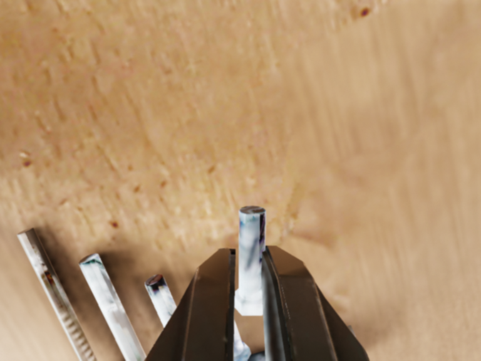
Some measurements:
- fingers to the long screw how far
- 3 inches
